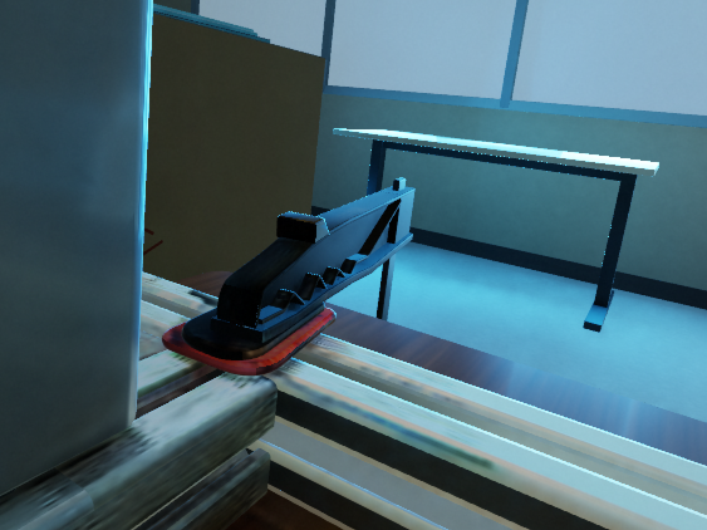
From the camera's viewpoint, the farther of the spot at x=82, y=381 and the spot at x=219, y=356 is the spot at x=219, y=356.
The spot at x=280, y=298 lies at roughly 18 cm from the camera.
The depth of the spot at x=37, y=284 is 10 cm.
